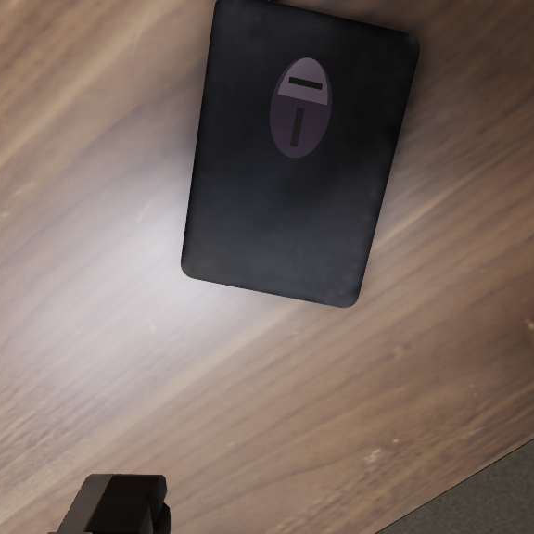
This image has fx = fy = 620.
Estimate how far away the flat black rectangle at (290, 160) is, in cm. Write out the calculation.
Real span ≈ 9.8 cm
Edges: (264, 292), (320, 12)
Span in pixels = √((320 − 264)² + (292 − 12)²) = 286 px
Distance from the camera = focal length × real span ÷ span in pixels = 620 × 9.8 ÷ 286 = 21.2 cm
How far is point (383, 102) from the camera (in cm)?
20.6
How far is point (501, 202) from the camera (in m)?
0.223
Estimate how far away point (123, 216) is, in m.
0.226
